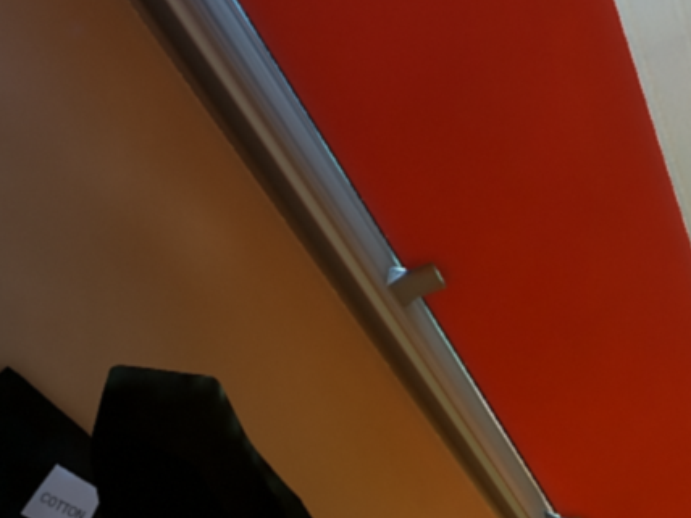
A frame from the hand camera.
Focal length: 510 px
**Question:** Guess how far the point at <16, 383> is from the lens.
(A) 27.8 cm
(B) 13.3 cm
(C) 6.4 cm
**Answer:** A

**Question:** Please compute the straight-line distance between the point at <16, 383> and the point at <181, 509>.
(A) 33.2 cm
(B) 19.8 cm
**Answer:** B

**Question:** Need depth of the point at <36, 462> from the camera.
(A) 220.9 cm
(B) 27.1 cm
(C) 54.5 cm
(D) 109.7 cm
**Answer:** B

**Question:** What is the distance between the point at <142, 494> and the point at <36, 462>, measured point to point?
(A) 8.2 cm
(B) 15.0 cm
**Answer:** B

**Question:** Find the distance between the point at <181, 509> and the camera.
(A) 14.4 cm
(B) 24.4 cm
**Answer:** A

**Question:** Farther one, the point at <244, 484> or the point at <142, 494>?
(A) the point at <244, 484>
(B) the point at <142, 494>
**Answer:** B

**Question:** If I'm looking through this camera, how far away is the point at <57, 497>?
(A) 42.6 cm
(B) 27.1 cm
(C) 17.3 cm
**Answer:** B

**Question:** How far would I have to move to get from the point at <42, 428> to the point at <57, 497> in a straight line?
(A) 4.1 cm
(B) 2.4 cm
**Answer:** A

